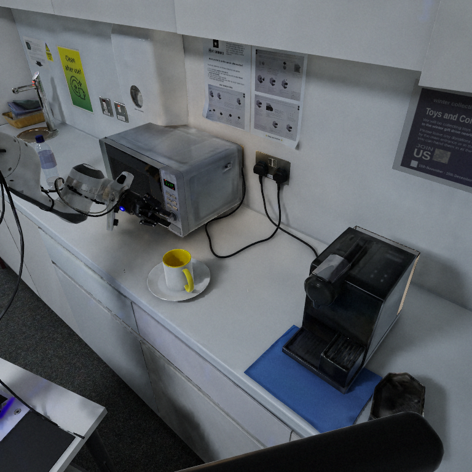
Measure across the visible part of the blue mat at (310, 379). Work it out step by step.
True size ≈ 24.6 cm
Edges: (266, 350), (360, 411)
Size in the image = √((360 - 266)² + (411 - 350)²) = 112 px
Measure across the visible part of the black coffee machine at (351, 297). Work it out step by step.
True size ≈ 36.3 cm
Edges: (318, 377), (378, 234)
Size in the image = √((378 - 318)² + (377 - 234)²) = 155 px
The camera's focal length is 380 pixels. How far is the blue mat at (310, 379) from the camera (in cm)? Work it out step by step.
Distance from the camera = focal length · true size / size in the image = 380 · 24.6 / 112 = 83.5 cm
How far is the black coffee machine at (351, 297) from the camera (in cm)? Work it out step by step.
Distance from the camera = focal length · true size / size in the image = 380 · 36.3 / 155 = 89.0 cm
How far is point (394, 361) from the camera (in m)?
0.913
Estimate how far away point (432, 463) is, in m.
0.215
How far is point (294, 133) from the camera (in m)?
1.159
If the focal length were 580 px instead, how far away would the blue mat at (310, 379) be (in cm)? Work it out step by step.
Distance from the camera = focal length · true size / size in the image = 580 · 24.6 / 112 = 127.4 cm
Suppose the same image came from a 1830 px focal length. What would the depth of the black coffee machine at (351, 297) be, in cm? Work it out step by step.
Distance from the camera = focal length · true size / size in the image = 1830 · 36.3 / 155 = 428.6 cm
